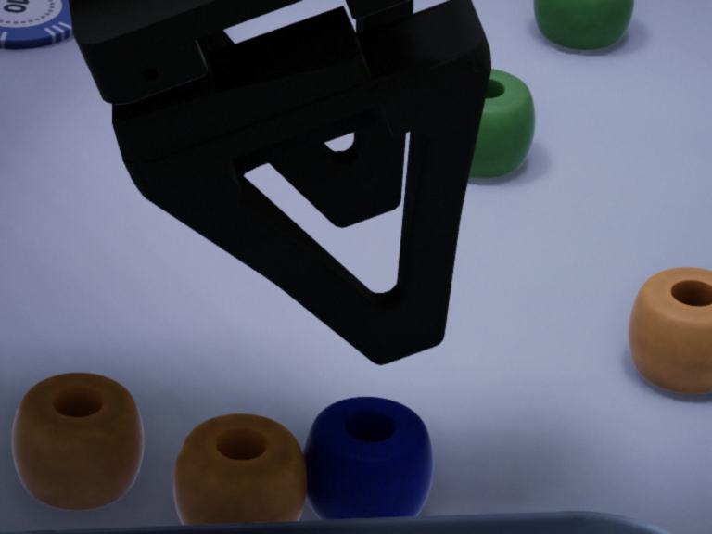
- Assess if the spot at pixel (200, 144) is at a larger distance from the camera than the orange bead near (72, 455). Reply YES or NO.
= NO
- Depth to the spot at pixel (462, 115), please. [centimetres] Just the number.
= 49.9
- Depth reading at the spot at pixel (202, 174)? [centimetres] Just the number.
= 49.3
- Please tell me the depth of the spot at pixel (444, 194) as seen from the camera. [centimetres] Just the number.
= 51.6
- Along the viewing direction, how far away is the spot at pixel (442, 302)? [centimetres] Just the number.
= 53.8
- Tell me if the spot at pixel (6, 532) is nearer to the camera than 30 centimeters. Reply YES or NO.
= NO
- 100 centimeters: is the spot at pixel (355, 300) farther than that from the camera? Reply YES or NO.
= NO
